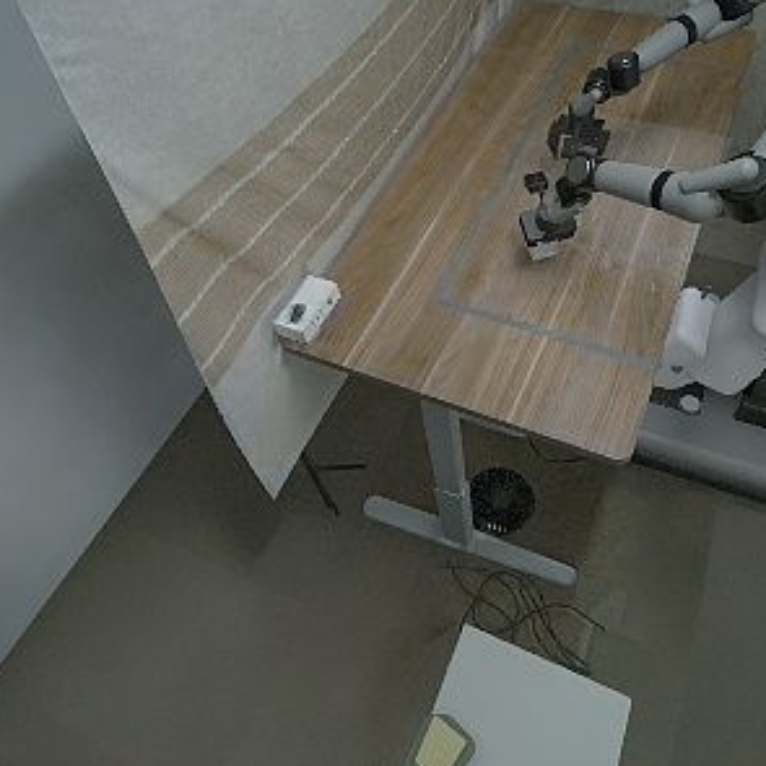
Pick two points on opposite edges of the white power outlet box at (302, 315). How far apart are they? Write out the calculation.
Physical span ~ 14.8 cm
Edge pixels: (287, 337), (329, 280)
Span in the image = sqrt((329 - 287)**2 + (337 - 280)**2) = 71 px
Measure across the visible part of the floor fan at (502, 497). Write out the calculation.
Physical span ~ 21.2 cm
Edge pixels: (502, 468), (502, 536)
Span in the image = 536 - 468 = 68 px
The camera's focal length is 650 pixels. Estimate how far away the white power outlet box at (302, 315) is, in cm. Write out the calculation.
Depth = focal length * physical span / span in the image = 650 * 14.8 / 71 = 135.5 cm
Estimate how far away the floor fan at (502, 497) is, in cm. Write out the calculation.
Depth = focal length * physical span / span in the image = 650 * 21.2 / 68 = 202.6 cm
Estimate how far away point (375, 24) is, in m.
1.335
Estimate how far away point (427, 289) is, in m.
1.378
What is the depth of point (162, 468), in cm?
216.5
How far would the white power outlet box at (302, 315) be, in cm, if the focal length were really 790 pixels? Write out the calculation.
Depth = focal length * physical span / span in the image = 790 * 14.8 / 71 = 164.7 cm
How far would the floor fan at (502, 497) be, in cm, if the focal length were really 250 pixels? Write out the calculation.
Depth = focal length * physical span / span in the image = 250 * 21.2 / 68 = 77.9 cm
